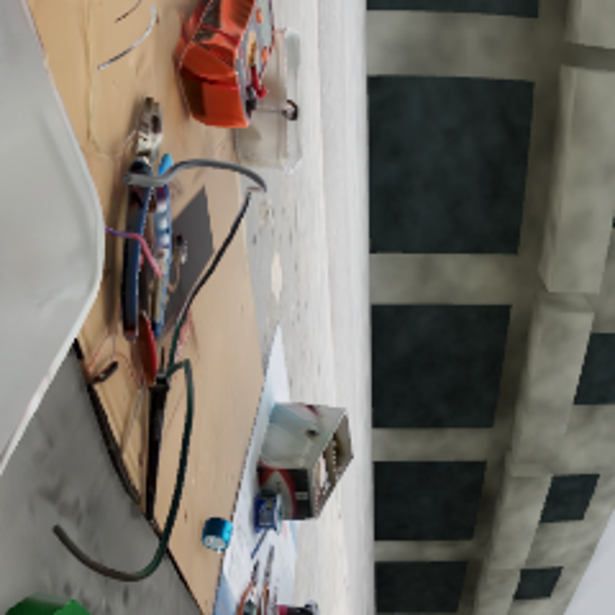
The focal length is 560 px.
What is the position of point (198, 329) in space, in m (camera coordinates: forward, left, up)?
(0.498, 0.098, -0.019)

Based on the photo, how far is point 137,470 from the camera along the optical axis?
0.356m

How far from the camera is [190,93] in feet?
1.426

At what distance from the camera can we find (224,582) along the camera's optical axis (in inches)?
20.44

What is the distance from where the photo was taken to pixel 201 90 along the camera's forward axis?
428 millimetres

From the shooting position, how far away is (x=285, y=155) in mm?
610

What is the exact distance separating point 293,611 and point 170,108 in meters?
0.686

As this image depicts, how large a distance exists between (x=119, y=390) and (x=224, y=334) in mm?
245

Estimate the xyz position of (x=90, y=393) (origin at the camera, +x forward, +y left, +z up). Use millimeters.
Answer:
(306, 126, -47)

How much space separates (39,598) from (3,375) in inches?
5.51

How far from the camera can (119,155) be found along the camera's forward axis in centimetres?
33.6

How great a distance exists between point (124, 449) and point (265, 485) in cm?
39.5

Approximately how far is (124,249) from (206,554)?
0.992 ft

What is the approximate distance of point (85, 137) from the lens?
29.3 centimetres

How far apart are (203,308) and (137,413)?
167 millimetres

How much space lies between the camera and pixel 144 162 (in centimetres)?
34.3

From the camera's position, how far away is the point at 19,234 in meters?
0.189

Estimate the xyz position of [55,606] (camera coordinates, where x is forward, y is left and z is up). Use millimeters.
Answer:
(216, 121, -133)
